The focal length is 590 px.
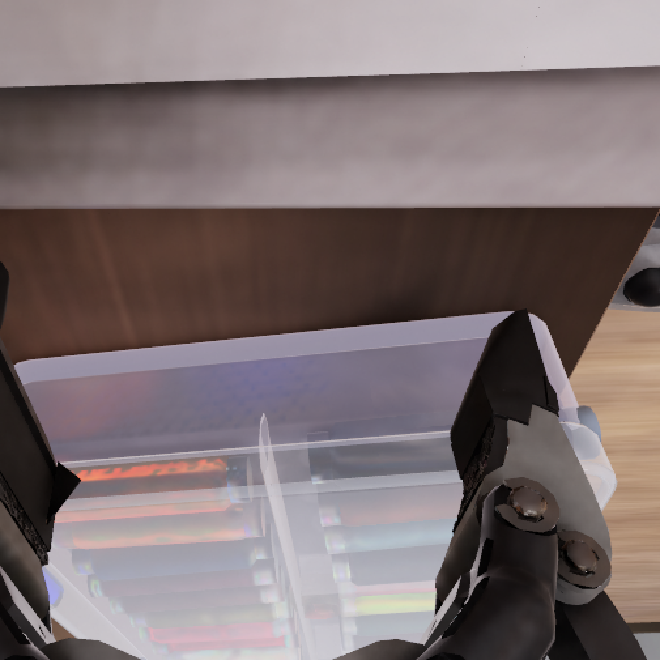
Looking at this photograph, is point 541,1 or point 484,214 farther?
point 484,214

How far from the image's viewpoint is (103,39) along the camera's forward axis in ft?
0.161

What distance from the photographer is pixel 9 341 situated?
15.8cm

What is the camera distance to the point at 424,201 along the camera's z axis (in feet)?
0.260

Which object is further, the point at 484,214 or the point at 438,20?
the point at 484,214

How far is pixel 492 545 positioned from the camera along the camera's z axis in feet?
0.269

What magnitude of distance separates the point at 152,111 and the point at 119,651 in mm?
62

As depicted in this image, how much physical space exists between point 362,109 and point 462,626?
5.9cm

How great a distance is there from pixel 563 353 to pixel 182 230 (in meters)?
0.114

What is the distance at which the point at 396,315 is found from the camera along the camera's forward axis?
0.164 m

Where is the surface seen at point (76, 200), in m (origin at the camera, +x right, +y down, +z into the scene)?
(-0.032, -0.016, 0.074)

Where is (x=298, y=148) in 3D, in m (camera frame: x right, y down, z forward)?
(-0.004, -0.021, 0.072)

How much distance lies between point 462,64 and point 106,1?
0.097ft

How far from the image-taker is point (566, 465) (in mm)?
101

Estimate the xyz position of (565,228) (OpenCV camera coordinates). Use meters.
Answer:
(0.054, -0.023, 0.148)

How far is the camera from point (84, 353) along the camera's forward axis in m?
0.163

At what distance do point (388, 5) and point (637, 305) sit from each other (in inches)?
26.63

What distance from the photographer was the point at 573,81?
70 mm

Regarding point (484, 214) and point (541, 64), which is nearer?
point (541, 64)

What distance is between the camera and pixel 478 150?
0.075m

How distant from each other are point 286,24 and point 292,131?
2.1 cm
